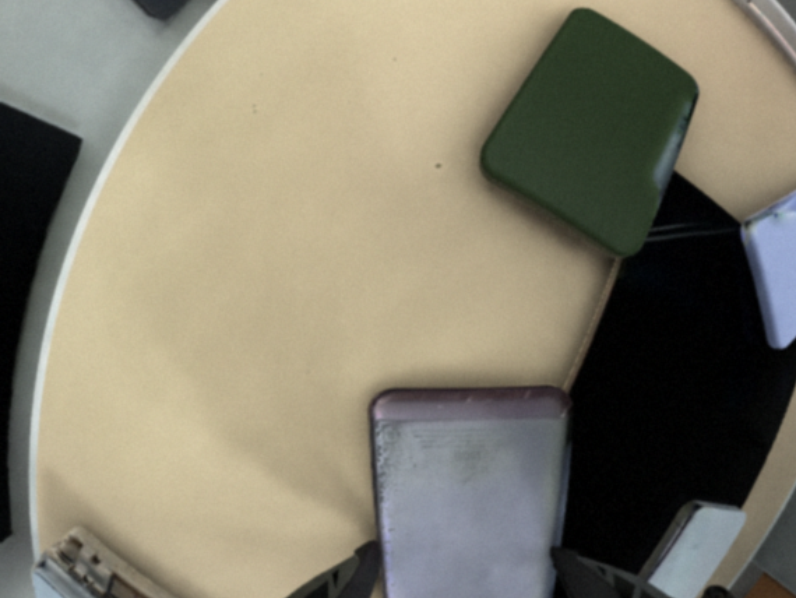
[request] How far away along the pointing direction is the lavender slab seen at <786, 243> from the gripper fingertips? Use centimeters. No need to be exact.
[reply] The lavender slab seen at <786, 243> is 1 centimeter ahead.
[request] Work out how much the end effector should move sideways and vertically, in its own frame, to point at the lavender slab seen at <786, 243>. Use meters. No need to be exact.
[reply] In the tool frame, pointing the fingers straight at the lavender slab seen at <786, 243> calls for a shift of 0.16 meters right and 0.12 meters up.
